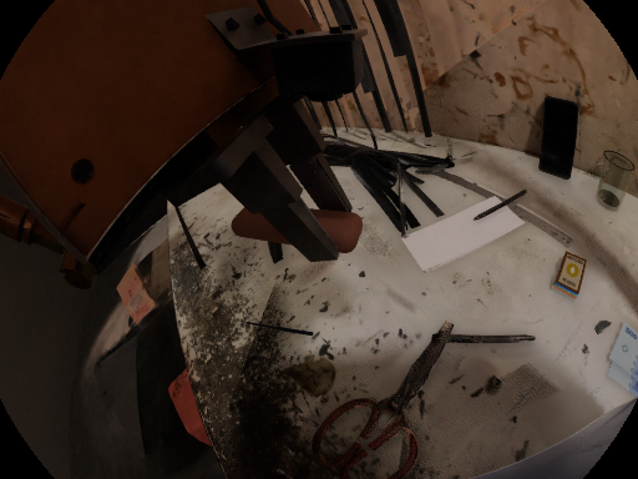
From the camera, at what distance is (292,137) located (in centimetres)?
10.7

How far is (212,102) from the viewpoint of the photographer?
5.0 centimetres

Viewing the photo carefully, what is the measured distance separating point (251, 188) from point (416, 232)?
309 millimetres

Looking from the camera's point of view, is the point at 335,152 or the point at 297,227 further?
the point at 335,152

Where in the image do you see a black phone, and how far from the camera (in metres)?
(566,131), 0.253 metres

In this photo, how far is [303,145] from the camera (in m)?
0.109

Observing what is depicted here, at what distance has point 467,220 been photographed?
0.323 metres

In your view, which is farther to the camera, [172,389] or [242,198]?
[172,389]

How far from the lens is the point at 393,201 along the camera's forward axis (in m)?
0.418

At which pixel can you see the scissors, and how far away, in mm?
[388, 412], 185 mm

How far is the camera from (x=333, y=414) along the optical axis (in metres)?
0.197

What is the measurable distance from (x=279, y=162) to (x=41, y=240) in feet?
1.671

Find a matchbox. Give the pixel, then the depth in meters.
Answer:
(567, 282), 0.174 meters

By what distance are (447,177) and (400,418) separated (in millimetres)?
409

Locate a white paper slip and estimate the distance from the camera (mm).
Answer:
(465, 241), 298 mm

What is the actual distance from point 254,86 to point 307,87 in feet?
0.053

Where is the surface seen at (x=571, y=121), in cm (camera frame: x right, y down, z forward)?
(45.8, -21.4, 23.6)

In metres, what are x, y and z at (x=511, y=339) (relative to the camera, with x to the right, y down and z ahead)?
(0.193, 0.101, 0.179)

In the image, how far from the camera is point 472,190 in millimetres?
365

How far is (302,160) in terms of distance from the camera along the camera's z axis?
11.4 centimetres

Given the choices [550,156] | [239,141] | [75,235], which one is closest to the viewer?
[75,235]
